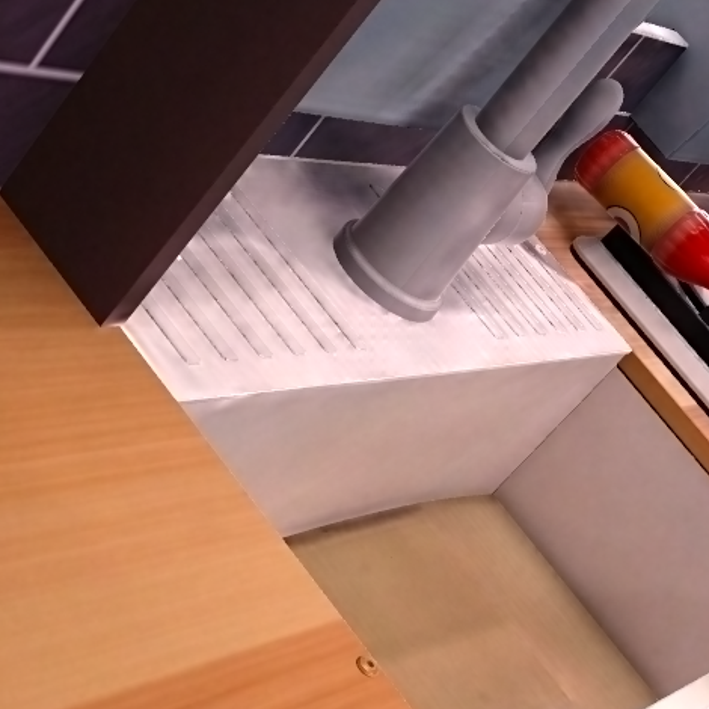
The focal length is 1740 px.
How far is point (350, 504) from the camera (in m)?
0.716
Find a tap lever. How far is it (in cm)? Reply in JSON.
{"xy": [583, 127], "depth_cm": 68.3}
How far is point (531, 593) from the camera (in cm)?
79.7
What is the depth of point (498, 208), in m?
0.650
